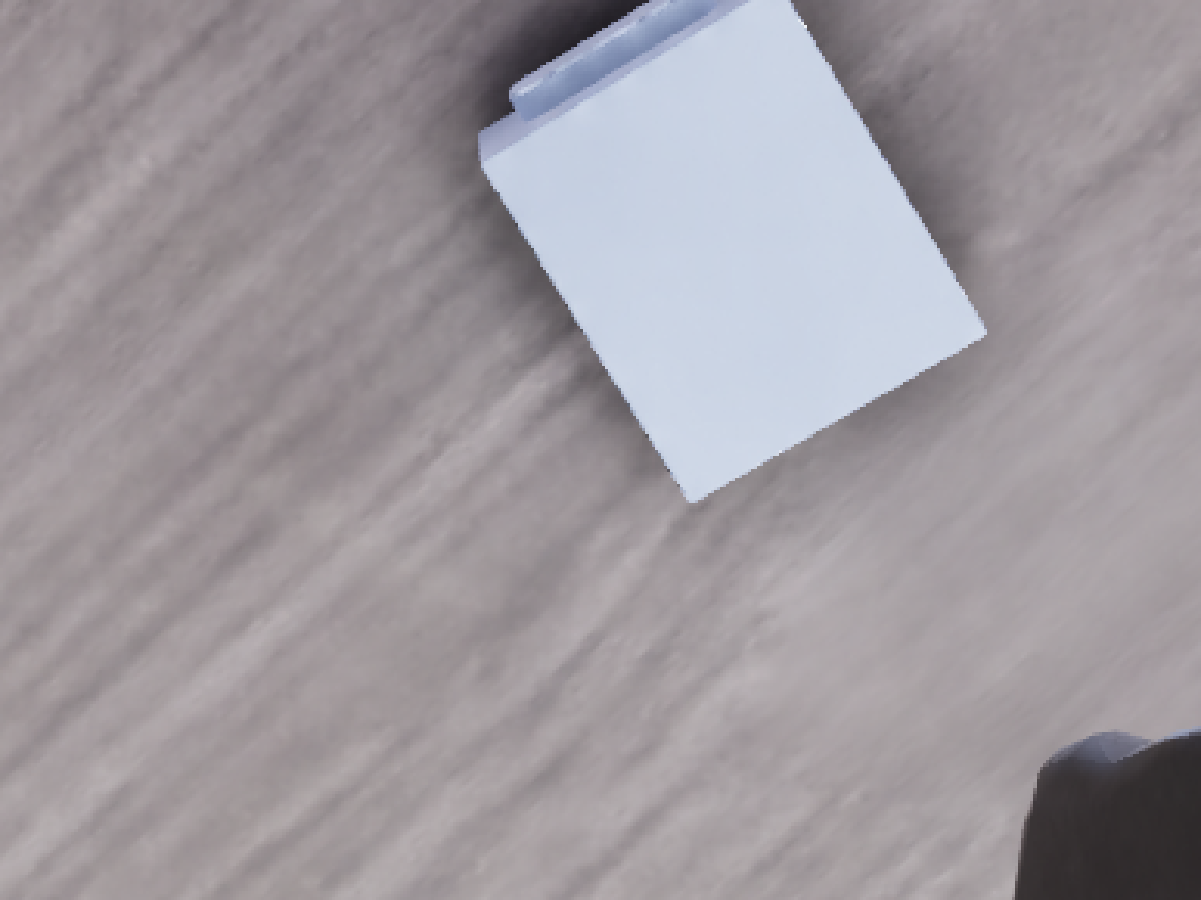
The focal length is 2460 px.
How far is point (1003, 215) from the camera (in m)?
0.157
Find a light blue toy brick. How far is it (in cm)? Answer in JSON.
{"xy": [656, 243], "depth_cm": 14.4}
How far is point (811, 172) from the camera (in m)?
0.143
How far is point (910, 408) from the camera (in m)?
0.159
